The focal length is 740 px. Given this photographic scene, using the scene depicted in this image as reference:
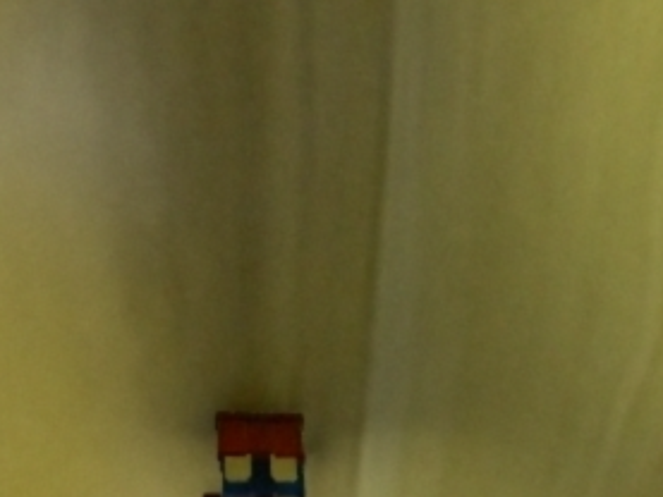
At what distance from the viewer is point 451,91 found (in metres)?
0.133

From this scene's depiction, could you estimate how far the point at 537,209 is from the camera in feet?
0.475

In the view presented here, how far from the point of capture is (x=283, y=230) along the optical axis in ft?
0.463

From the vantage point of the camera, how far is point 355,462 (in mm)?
167

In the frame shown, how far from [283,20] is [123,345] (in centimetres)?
7.2

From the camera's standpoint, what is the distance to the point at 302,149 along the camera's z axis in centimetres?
13.5

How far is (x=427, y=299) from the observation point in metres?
0.151

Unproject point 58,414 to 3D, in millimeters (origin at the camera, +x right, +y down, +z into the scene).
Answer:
(-60, 36, 153)

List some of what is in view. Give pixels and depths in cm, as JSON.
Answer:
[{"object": "red fuse", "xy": [269, 428], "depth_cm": 15.5}]

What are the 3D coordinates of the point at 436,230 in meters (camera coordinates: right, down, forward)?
(0.021, -0.004, 0.144)

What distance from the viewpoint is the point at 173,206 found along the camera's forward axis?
5.37 inches

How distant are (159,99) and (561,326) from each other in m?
0.096

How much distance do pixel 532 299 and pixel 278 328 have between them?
5.4cm

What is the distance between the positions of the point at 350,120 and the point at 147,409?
7.6 centimetres

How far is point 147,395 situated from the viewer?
0.503 ft
